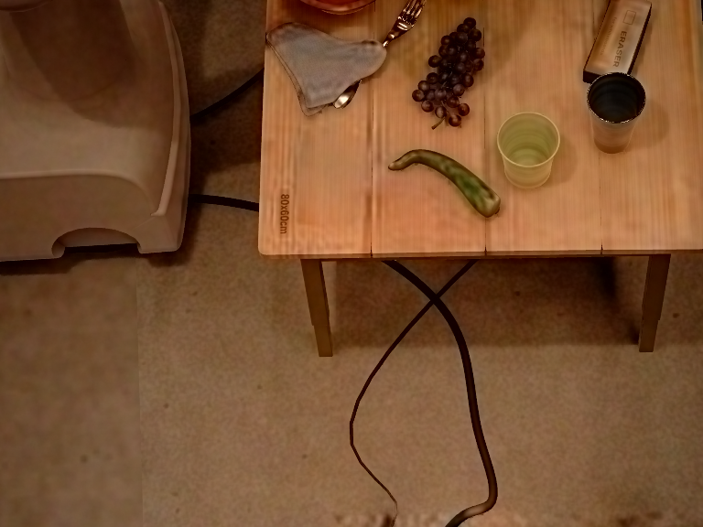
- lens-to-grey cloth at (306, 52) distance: 2.97 meters
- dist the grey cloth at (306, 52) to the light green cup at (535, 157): 0.34 meters
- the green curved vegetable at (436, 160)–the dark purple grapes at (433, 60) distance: 0.15 meters
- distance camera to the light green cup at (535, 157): 2.90 meters
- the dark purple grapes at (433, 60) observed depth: 2.94 meters
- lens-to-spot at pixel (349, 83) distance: 2.95 meters
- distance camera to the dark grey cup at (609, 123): 2.80 meters
